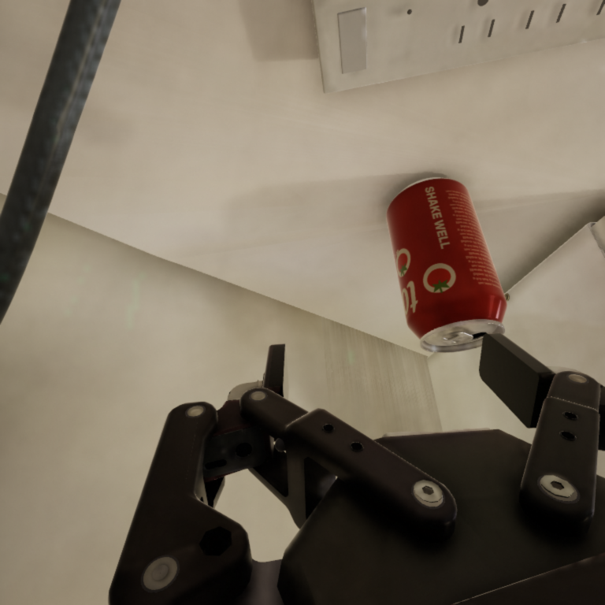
In gripper coordinates, the vertical delta from the gripper's pointing axis to the point at (366, 63) is 125 mm up.
In gripper coordinates, the vertical delta from the gripper's pointing axis to the red drink can seen at (447, 261) is 23 mm up.
The end effector reaches the point at (300, 255) with its fingertips after moving 32 mm left, 2 mm up and 204 mm forward.
